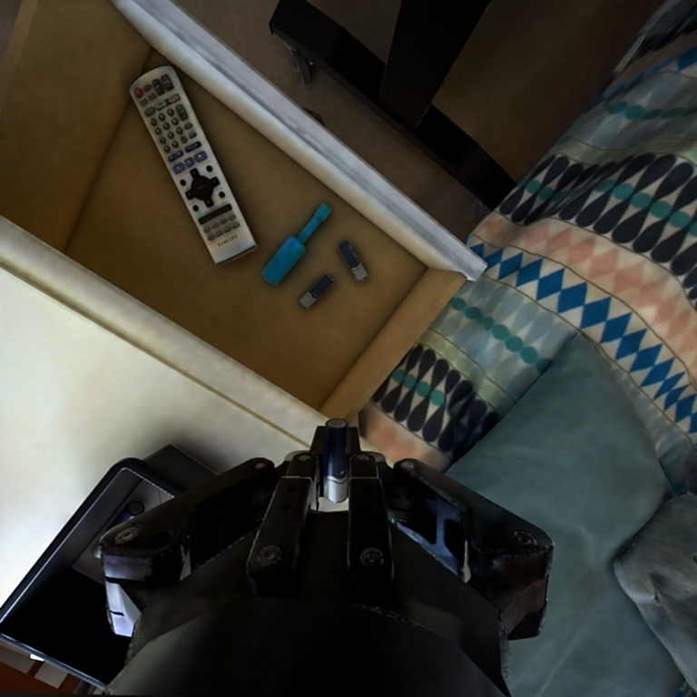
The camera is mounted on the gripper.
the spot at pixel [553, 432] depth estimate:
10.4in
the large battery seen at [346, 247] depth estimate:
13.7in
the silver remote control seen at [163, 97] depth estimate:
11.8in
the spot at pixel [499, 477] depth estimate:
10.4in
